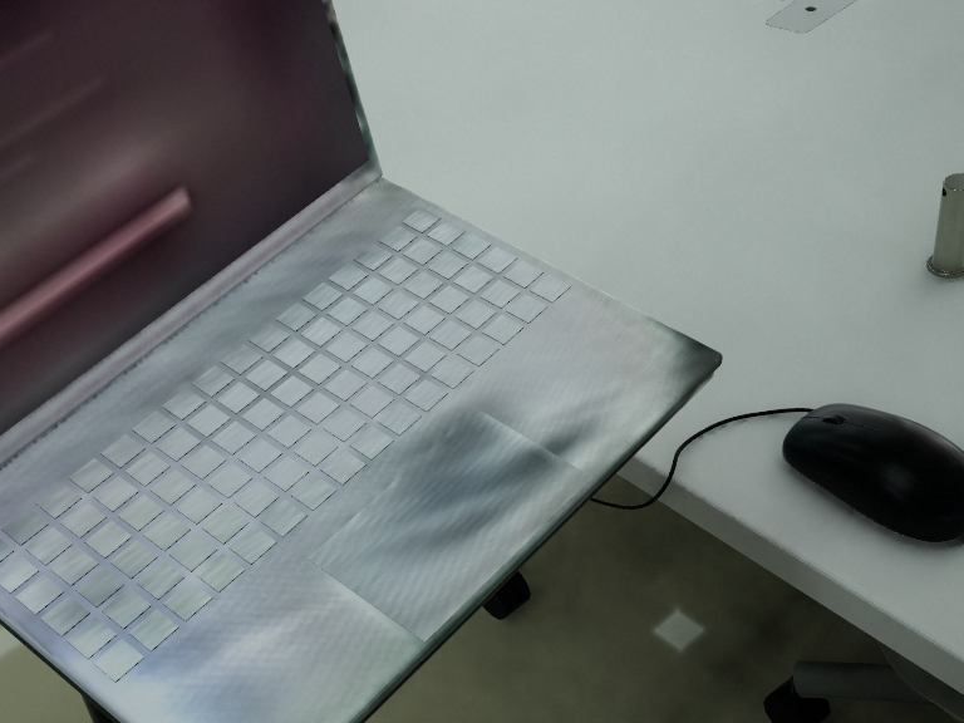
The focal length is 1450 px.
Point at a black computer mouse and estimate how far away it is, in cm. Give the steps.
Location: (867, 448)
Edges: (860, 513), (907, 419)
Apparent span = √((907 − 860)² + (513 − 419)²) = 105 px
True span ≈ 5.9 cm
Depth = focal length × true span / apparent span = 1450 × 5.9 / 105 = 81.5 cm
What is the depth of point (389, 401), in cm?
65.5
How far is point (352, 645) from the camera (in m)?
0.567
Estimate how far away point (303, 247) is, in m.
0.732
